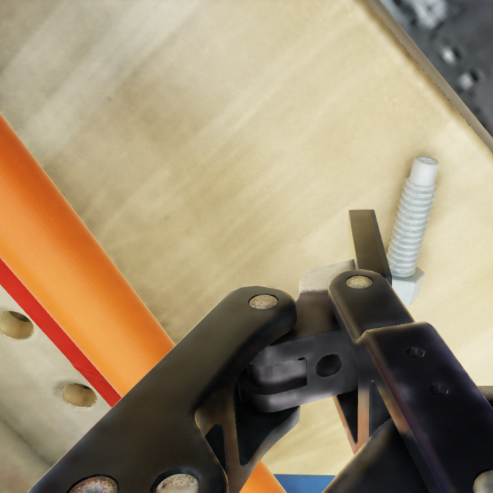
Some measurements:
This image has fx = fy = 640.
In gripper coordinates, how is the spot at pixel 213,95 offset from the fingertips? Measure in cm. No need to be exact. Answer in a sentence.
The gripper-frame move from the fingertips to the spot at pixel 213,95 is 6 cm left, 3 cm up and 5 cm forward.
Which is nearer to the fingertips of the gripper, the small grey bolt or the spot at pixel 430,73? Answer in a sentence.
Comparing the small grey bolt with the spot at pixel 430,73, the fingertips are nearer to the small grey bolt.
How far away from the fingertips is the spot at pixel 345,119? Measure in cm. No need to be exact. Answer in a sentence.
Distance from the claw tips to the spot at pixel 345,119 is estimated at 6 cm.
